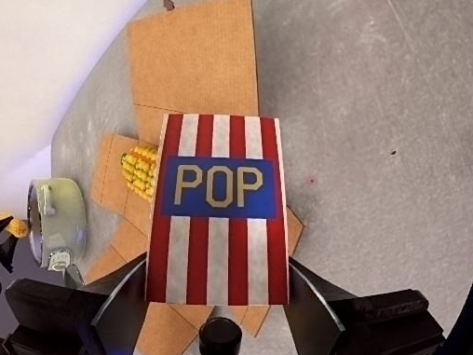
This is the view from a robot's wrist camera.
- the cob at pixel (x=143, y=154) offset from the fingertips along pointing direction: 24 centimeters
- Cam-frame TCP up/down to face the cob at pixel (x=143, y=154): up
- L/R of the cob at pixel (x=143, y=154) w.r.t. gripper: left
